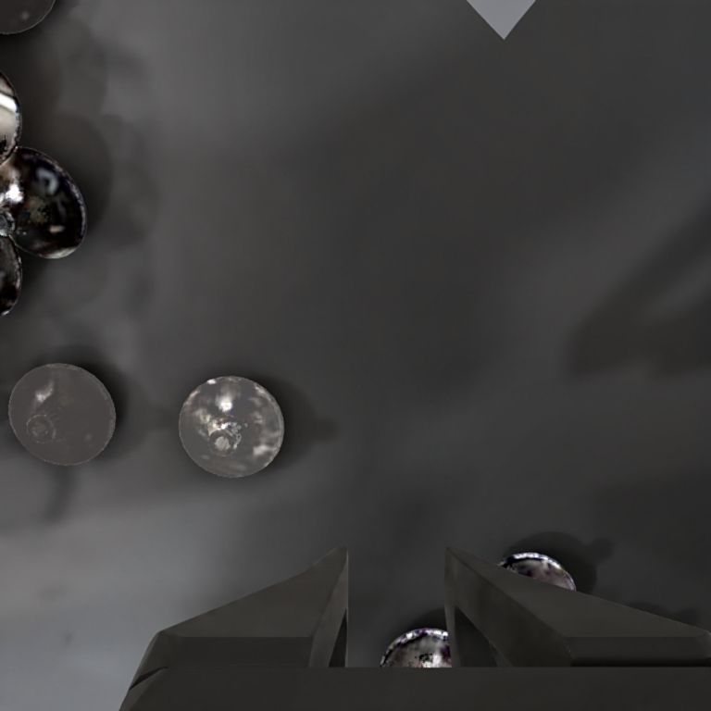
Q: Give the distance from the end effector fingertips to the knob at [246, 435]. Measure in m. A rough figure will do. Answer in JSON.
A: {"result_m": 0.06}
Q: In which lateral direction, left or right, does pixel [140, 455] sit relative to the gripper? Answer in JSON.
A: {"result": "left"}
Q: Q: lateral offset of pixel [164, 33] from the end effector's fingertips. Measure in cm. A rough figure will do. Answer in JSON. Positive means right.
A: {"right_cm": -6}
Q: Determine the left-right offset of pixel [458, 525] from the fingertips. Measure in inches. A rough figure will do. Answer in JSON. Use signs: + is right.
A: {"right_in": 1}
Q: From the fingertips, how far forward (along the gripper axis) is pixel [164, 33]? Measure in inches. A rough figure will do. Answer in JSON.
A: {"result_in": 2}
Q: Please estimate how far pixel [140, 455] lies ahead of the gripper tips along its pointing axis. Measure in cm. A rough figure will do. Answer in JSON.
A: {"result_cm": 5}
